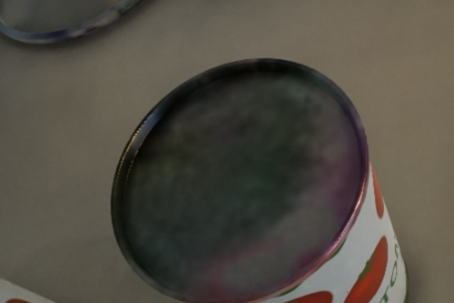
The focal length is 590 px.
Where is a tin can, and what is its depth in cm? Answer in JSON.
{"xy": [294, 245], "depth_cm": 15.2}
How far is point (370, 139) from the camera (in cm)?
27.3
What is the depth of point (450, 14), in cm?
28.0
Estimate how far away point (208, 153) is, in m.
0.17
